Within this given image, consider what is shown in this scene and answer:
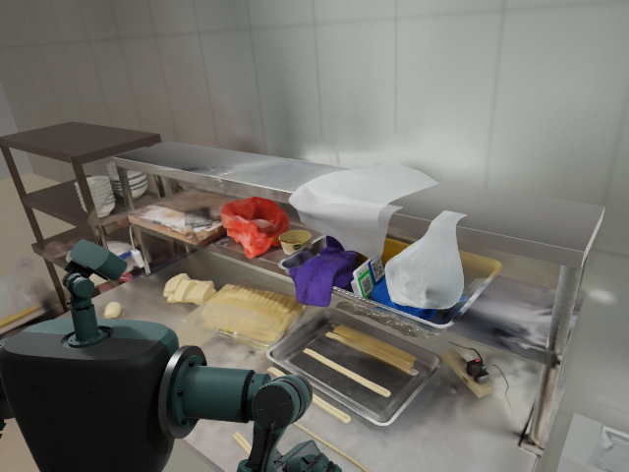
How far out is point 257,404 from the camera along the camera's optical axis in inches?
28.46

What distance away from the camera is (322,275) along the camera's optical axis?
50.33 inches

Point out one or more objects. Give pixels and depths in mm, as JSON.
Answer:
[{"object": "white plastic bag", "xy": [408, 279], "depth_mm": 1083}, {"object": "pale sliced dough block", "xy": [259, 307], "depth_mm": 1704}, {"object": "steel baking tray", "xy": [319, 324], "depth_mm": 1678}, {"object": "white plastic sheet", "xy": [362, 203], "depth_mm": 1152}]

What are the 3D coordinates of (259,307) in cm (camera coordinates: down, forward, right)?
(27.4, 170.4, -21.0)

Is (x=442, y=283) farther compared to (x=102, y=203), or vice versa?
(x=102, y=203)

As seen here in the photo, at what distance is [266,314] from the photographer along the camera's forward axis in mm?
1668

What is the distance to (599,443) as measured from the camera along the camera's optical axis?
4.249 feet

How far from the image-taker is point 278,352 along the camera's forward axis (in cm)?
153.7

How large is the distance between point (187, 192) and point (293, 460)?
1.48 meters

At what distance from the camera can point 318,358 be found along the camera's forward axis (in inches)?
58.97

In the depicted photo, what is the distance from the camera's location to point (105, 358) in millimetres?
768

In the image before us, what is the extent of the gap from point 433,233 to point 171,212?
124.8 centimetres

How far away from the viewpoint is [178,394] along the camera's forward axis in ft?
2.55

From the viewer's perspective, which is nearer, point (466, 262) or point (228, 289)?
point (466, 262)

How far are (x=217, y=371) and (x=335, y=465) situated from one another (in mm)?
324

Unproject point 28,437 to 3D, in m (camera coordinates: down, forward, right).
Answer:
(0.381, 0.840, -0.544)

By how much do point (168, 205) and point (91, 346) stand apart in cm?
126.6

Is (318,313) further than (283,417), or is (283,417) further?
(318,313)
